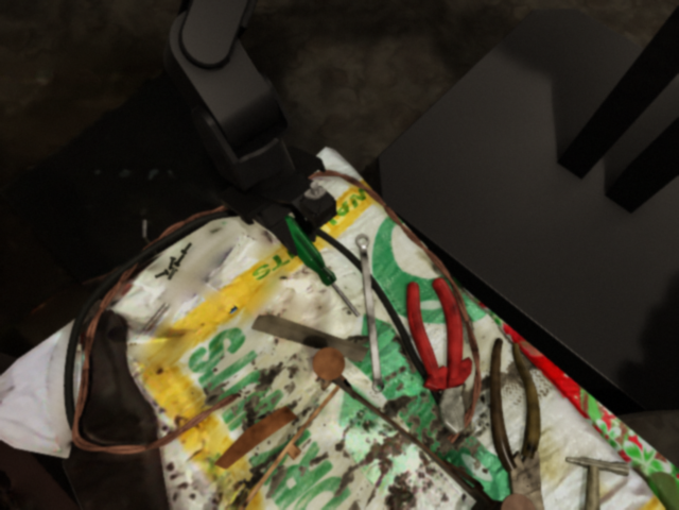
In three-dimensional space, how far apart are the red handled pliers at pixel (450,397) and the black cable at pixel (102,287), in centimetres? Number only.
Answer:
42.9
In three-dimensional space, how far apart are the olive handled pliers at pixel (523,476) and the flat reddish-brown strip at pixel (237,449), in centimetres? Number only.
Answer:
30.7
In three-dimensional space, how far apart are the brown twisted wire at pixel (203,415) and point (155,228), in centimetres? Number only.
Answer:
57.9
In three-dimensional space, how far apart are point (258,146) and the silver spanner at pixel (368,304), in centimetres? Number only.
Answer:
23.7
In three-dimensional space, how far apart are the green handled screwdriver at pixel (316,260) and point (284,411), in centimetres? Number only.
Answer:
17.3
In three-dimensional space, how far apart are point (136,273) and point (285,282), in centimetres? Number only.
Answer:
18.7
